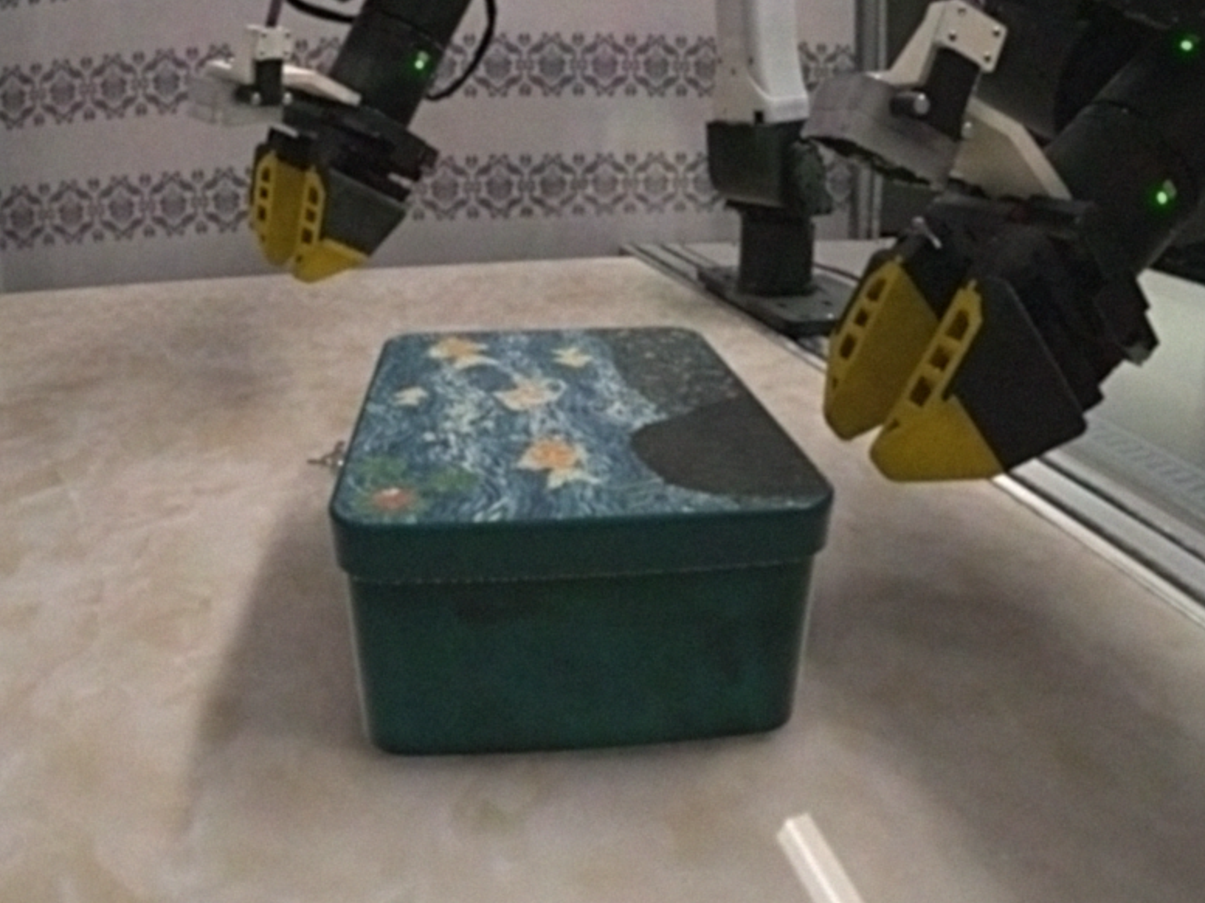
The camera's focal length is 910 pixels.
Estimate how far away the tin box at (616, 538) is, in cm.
22.3
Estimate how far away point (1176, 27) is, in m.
0.237
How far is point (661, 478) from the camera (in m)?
0.231
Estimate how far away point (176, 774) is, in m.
0.216
